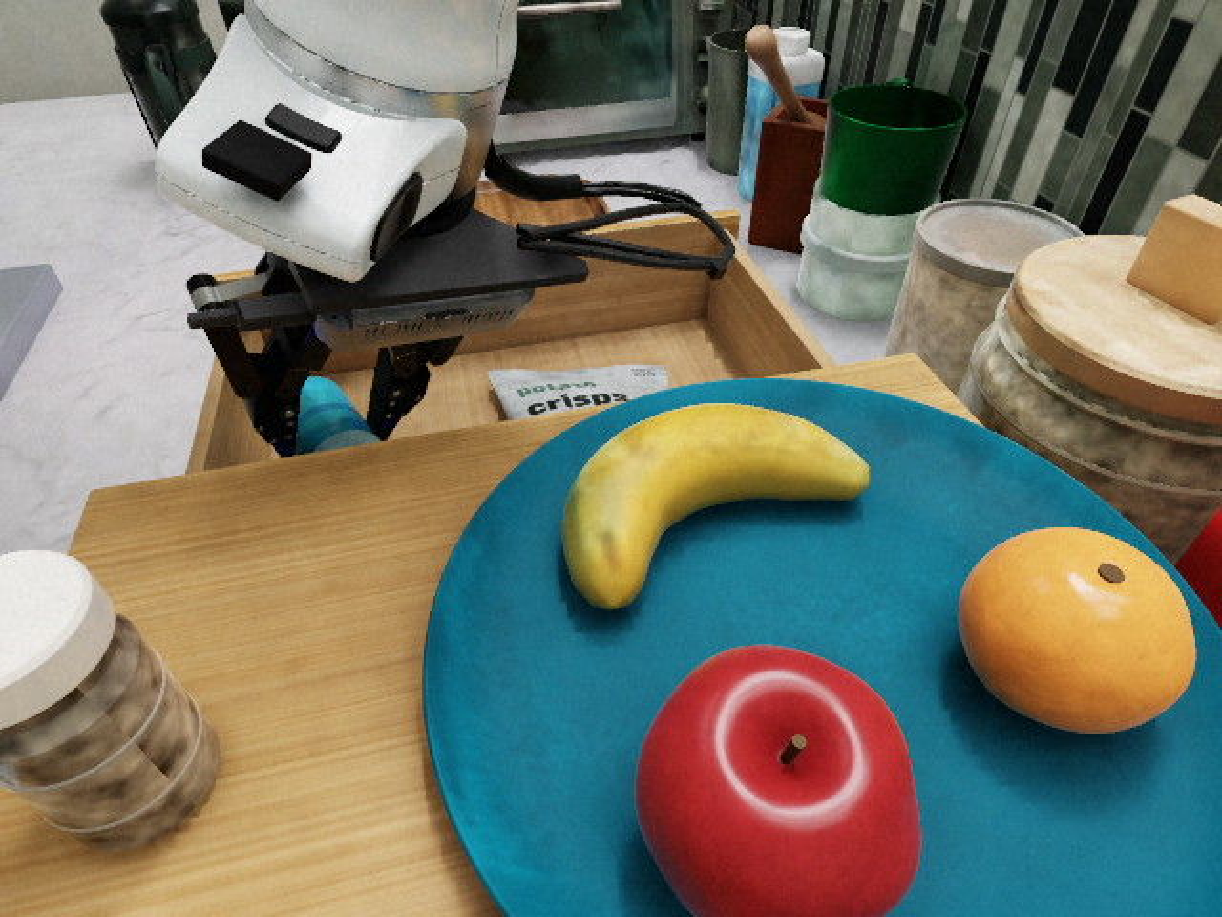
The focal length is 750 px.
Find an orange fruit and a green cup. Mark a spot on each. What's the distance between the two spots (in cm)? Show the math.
Orange fruit: at (1108, 616), depth: about 20.2 cm
Green cup: at (875, 155), depth: about 57.8 cm
Difference in the image plane: about 28.6 cm
Depth difference = 57.8 - 20.2 = 37.6 cm
Distance = sqrt(difference in the image plane^2 + depth difference^2) = sqrt(28.6^2 + 37.6^2) = 47.2 cm
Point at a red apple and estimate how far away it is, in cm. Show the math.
Position in the image: (812, 793)
Edges: (636, 781), (914, 781)
Span in pixels = 914 - 636 = 278 px
Real span: about 6.4 cm
Depth = focal length * real span / span in pixels = 750 * 6.4 / 278 = 17.3 cm
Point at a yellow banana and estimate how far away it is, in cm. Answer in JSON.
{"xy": [716, 470], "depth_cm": 28.3}
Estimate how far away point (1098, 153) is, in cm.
49.1
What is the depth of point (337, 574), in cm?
29.0
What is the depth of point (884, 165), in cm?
58.0
